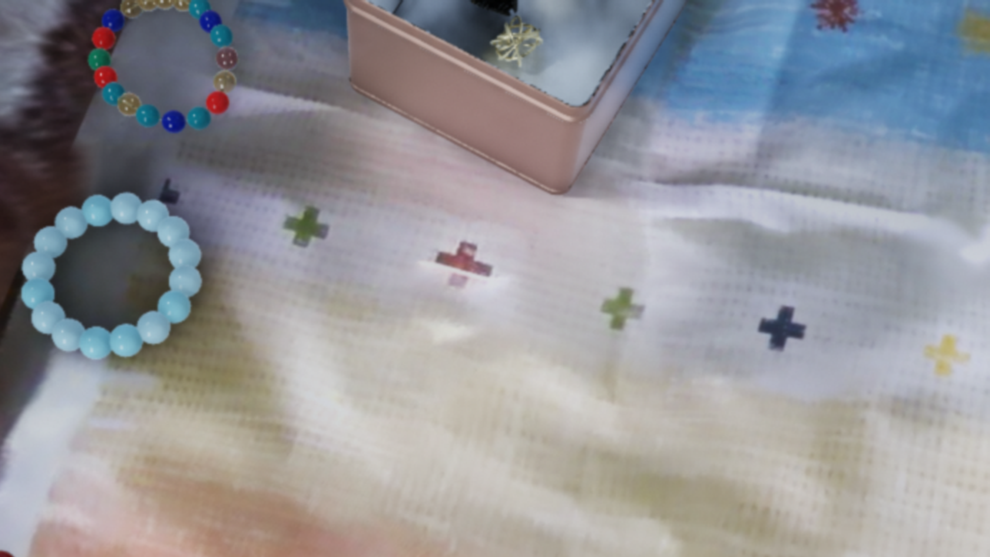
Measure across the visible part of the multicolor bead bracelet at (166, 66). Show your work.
Physical size: about 6.0 cm
Edges: (90, 66), (234, 66)
Size in the image = 234 - 90 = 144 px
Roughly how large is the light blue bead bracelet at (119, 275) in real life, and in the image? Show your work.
Physical size: about 6.5 cm
Edges: (28, 280), (198, 272)
Size in the image = sqrt((198 - 28)^2 + (280 - 272)^2) = 170 px
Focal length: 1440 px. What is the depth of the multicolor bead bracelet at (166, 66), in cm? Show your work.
Distance = focal length * physical size / size in the image = 1440 * 6.0 / 144 = 60.0 cm
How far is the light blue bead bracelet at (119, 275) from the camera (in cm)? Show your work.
Distance = focal length * physical size / size in the image = 1440 * 6.5 / 170 = 55.1 cm
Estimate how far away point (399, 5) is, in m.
0.605
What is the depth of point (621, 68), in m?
0.532
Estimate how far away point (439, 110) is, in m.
0.569
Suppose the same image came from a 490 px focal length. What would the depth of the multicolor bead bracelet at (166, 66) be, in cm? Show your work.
Distance = focal length * physical size / size in the image = 490 * 6.0 / 144 = 20.4 cm
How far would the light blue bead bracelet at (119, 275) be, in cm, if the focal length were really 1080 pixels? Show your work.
Distance = focal length * physical size / size in the image = 1080 * 6.5 / 170 = 41.3 cm
